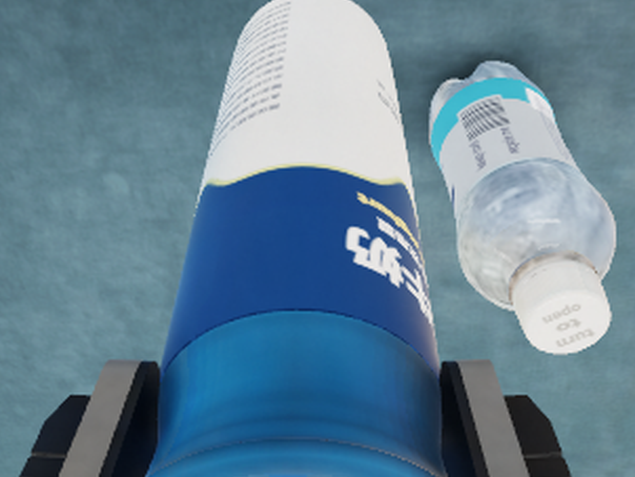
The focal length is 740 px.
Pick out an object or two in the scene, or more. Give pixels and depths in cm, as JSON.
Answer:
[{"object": "clear water bottle", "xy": [507, 169], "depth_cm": 28.4}]

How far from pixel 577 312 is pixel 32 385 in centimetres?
39.4

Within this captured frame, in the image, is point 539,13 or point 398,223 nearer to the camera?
point 398,223

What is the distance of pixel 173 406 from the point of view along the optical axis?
10.5 centimetres

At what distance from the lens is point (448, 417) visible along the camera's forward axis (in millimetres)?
108

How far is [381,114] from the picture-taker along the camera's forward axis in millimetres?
166

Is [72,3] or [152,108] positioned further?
[152,108]

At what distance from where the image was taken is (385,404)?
9.8cm

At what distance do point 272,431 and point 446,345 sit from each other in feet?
1.351

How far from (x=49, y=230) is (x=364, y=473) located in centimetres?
38.7

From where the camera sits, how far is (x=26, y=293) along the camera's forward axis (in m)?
0.461

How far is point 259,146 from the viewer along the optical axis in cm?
14.5

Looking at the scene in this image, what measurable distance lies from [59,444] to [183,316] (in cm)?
2.6

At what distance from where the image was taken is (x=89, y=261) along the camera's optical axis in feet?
1.463

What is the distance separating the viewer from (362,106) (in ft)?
0.531

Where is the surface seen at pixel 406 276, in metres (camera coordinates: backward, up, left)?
(-0.123, -0.006, -0.015)

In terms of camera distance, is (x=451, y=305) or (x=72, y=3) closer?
(x=72, y=3)

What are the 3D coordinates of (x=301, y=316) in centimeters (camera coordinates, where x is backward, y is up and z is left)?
(-10.4, -1.1, 0.2)
